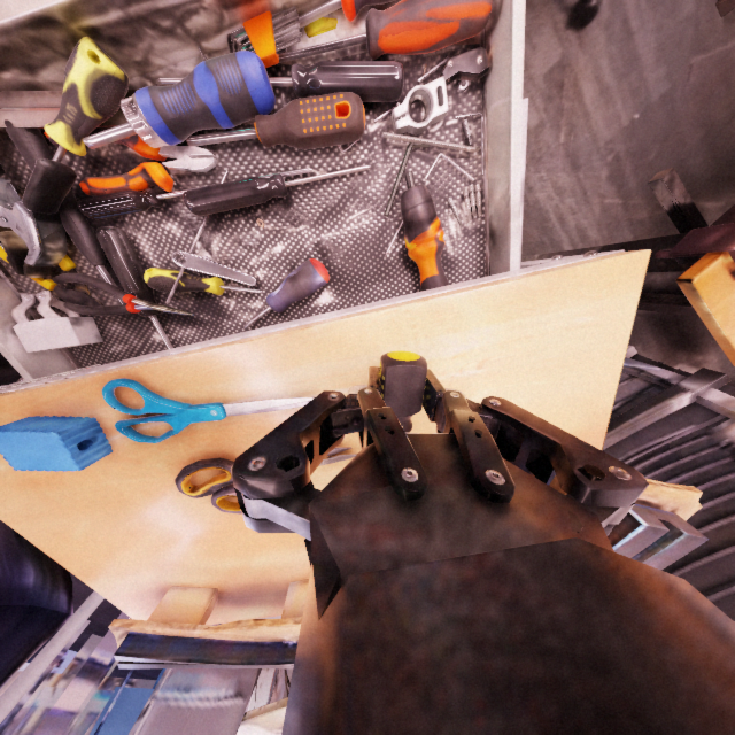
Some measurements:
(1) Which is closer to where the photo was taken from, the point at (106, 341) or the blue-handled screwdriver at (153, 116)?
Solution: blue-handled screwdriver at (153, 116)
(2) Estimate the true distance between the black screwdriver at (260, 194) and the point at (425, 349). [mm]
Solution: 235
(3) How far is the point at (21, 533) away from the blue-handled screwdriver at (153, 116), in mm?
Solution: 506
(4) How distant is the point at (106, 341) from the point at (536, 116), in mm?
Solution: 1398
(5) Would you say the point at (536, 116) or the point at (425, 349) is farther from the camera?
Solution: point at (536, 116)
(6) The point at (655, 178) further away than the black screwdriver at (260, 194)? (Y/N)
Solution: Y
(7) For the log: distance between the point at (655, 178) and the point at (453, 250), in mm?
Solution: 703
